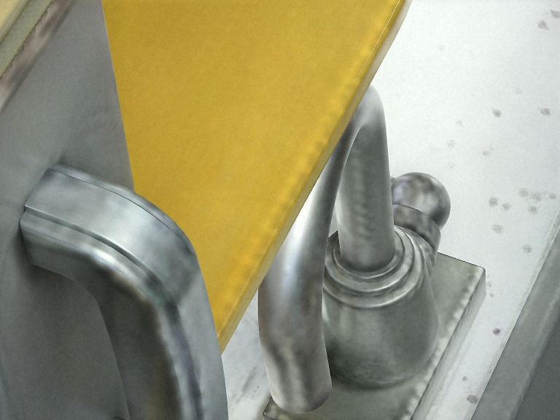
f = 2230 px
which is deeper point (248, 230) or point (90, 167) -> Point (248, 230)
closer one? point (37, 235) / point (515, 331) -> Point (37, 235)
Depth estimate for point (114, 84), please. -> 0.436 metres
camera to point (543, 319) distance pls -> 0.835 metres
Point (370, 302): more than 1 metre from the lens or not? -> No
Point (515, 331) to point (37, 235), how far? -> 0.442 metres
